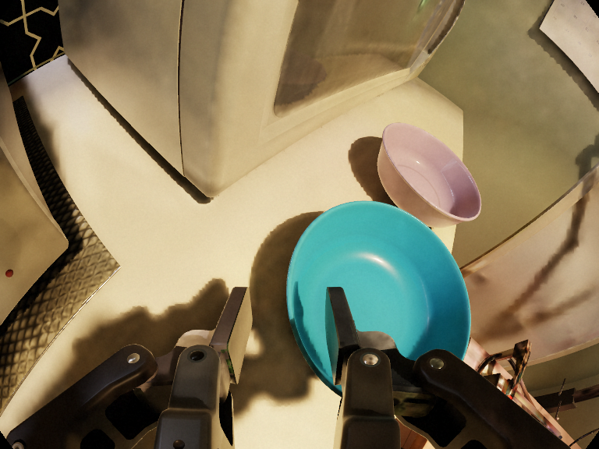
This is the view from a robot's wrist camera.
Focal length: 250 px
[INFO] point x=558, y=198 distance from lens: 438 mm
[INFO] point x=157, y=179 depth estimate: 160 mm
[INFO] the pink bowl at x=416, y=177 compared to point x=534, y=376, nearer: the pink bowl at x=416, y=177
